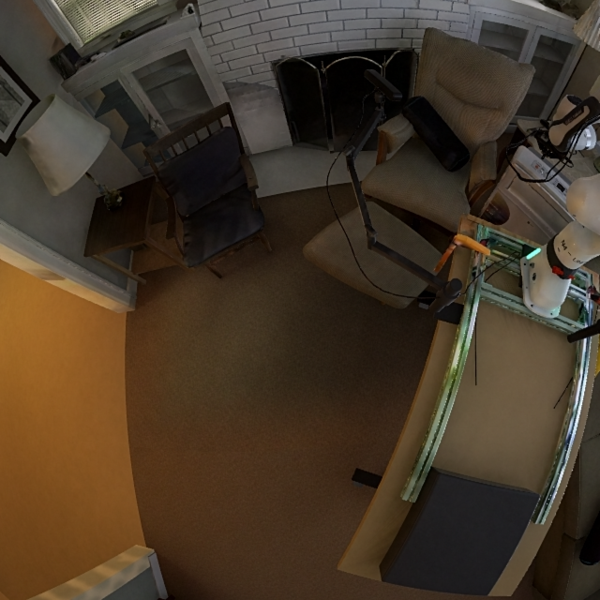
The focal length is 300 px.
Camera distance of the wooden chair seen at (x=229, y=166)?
about 4.7 feet
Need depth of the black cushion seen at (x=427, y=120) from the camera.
about 4.1 feet
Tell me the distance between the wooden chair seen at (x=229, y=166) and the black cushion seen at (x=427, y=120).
about 3.4 feet
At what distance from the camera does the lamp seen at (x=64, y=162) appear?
about 3.1 feet
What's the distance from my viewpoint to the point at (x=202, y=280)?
about 6.2 feet
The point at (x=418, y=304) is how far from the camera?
about 5.4 feet
